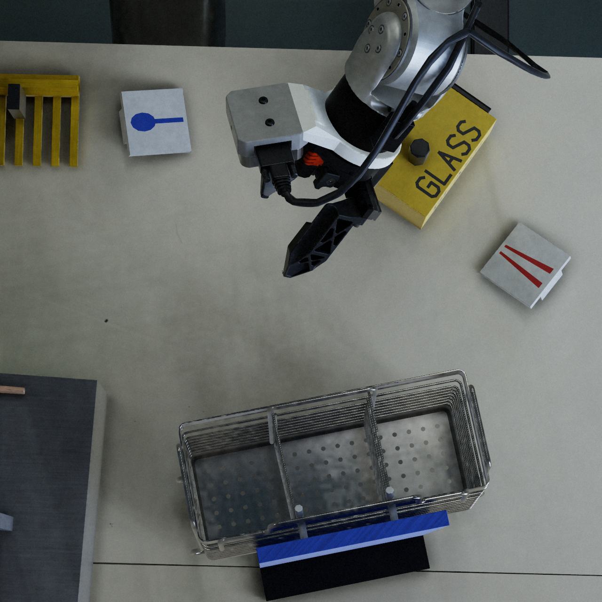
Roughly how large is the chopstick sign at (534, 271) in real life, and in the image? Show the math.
True span ≈ 5.1 cm
Edge pixels: (499, 247), (554, 285)
Span in the image = sqrt((554 - 499)^2 + (285 - 247)^2) = 67 px
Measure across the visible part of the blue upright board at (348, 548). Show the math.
True span ≈ 12.3 cm
Edge pixels: (259, 566), (428, 533)
Span in the image = sqrt((428 - 259)^2 + (566 - 533)^2) = 172 px
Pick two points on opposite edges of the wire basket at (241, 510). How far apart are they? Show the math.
True span ≈ 21.5 cm
Edge pixels: (185, 494), (485, 435)
Span in the image = sqrt((485 - 185)^2 + (494 - 435)^2) = 306 px
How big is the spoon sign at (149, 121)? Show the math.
True span ≈ 5.1 cm
Edge pixels: (120, 124), (186, 119)
Span in the image = sqrt((186 - 120)^2 + (124 - 119)^2) = 66 px
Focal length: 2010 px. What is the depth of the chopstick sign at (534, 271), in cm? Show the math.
Distance = focal length * true span / span in the image = 2010 * 5.1 / 67 = 153.0 cm
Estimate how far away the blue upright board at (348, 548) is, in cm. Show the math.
Distance = focal length * true span / span in the image = 2010 * 12.3 / 172 = 143.7 cm
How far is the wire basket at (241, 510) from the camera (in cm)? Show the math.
Distance = focal length * true span / span in the image = 2010 * 21.5 / 306 = 141.2 cm
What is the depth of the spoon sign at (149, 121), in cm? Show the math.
Distance = focal length * true span / span in the image = 2010 * 5.1 / 66 = 155.3 cm
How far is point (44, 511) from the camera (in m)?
1.41
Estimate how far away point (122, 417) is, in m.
1.51
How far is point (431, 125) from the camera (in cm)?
149.7
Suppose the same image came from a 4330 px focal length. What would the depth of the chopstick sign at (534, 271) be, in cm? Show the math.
Distance = focal length * true span / span in the image = 4330 * 5.1 / 67 = 329.6 cm
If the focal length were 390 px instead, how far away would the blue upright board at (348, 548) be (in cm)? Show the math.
Distance = focal length * true span / span in the image = 390 * 12.3 / 172 = 27.9 cm
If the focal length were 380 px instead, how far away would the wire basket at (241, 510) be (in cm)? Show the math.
Distance = focal length * true span / span in the image = 380 * 21.5 / 306 = 26.7 cm
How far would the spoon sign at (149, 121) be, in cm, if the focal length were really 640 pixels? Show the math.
Distance = focal length * true span / span in the image = 640 * 5.1 / 66 = 49.5 cm
